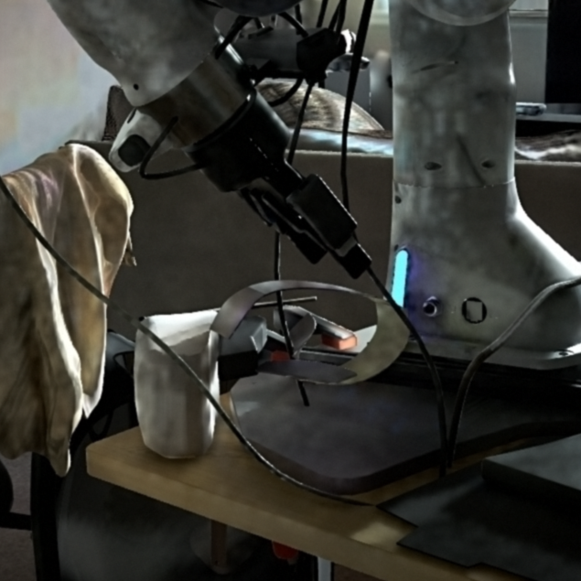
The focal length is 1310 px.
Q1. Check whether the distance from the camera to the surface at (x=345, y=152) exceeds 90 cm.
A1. Yes.

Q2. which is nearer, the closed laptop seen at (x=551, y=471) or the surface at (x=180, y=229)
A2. The closed laptop seen at (x=551, y=471).

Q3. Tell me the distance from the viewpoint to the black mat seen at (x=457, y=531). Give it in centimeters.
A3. 89.0 cm.

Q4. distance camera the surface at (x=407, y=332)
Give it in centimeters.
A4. 112.7 cm.

